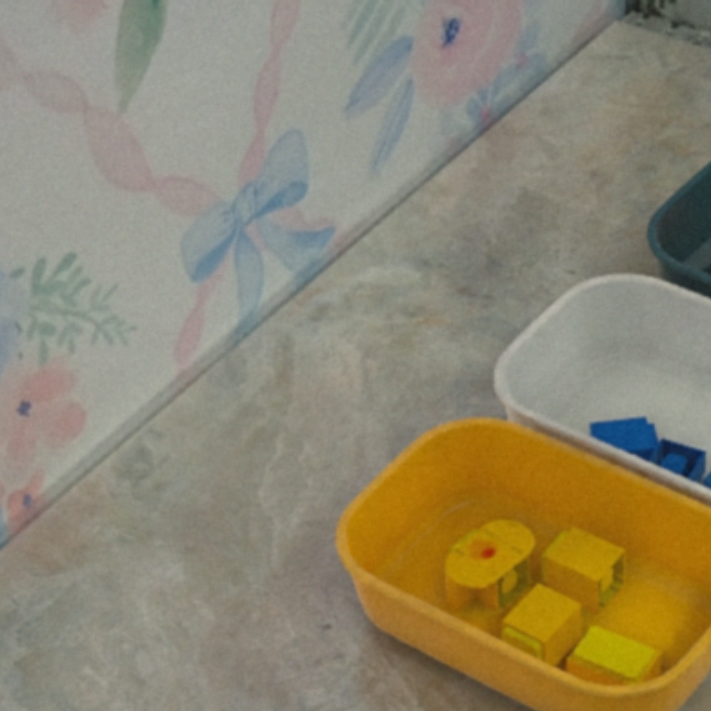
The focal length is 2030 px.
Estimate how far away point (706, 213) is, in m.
1.497
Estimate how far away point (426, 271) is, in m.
1.531
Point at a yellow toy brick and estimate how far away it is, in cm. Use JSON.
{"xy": [504, 566], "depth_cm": 126.7}
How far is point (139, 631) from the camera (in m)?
1.302
